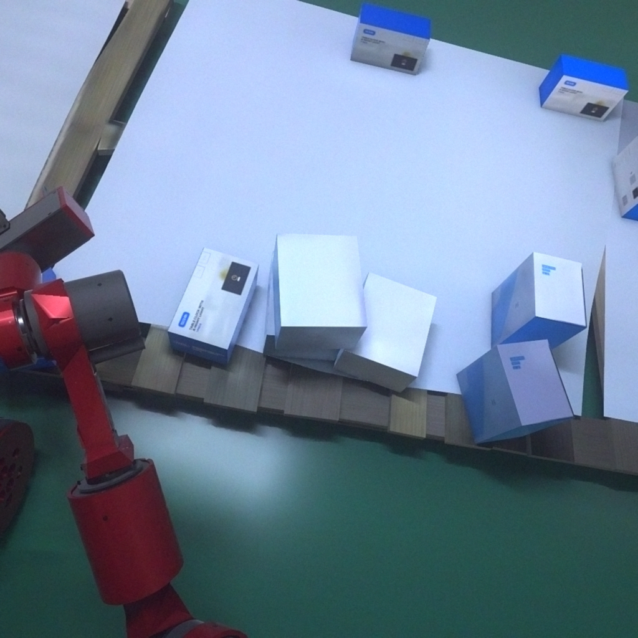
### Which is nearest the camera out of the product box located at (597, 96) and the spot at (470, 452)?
The spot at (470, 452)

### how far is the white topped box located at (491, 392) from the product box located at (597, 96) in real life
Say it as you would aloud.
Eighty-five centimetres

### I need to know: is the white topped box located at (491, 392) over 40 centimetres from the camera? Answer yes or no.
Yes

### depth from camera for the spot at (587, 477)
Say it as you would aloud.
Ninety-seven centimetres

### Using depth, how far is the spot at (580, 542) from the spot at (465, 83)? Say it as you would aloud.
One hundred three centimetres

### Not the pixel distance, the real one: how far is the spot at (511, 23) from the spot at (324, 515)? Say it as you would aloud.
One hundred fifty centimetres

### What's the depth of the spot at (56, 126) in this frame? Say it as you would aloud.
Ninety-nine centimetres

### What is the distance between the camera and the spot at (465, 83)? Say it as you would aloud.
One hundred twenty-four centimetres

